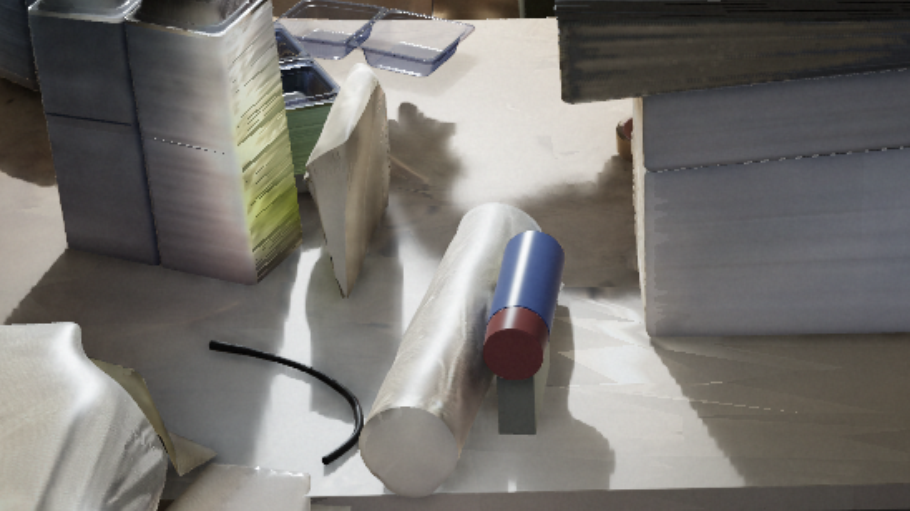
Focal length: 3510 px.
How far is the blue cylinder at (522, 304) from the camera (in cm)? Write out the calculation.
Real size ≈ 5.3 cm
Edges: (493, 298), (554, 312)
Size in the image = √((554 - 493)² + (312 - 298)²) = 63 px
Distance = focal length · real size / size in the image = 3510 · 5.3 / 63 = 295.3 cm
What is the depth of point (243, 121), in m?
3.211
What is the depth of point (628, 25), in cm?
298.4
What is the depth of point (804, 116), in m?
3.065
